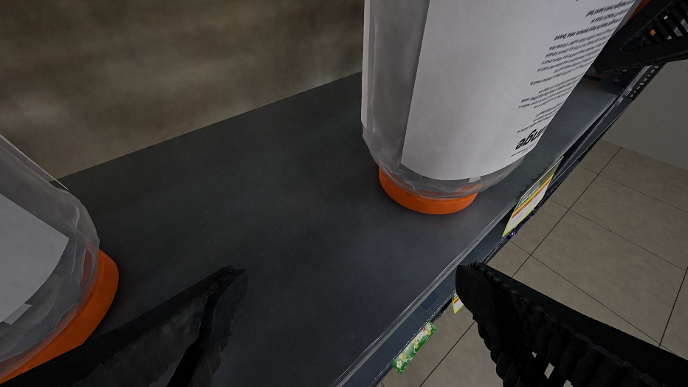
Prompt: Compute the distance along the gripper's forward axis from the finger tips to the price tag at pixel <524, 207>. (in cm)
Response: Roughly 17.6 centimetres.

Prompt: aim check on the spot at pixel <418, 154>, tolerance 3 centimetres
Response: No.

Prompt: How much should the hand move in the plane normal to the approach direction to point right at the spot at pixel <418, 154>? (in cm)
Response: Right by 4.9 centimetres, up by 2.4 centimetres.

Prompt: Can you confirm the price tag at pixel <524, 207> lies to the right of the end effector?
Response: Yes.

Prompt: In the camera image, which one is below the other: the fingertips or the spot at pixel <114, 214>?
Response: The fingertips.

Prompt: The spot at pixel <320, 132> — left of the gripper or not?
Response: Yes.

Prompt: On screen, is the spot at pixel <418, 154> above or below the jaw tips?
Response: Above.

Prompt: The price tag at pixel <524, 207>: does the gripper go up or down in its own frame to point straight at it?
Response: Down.

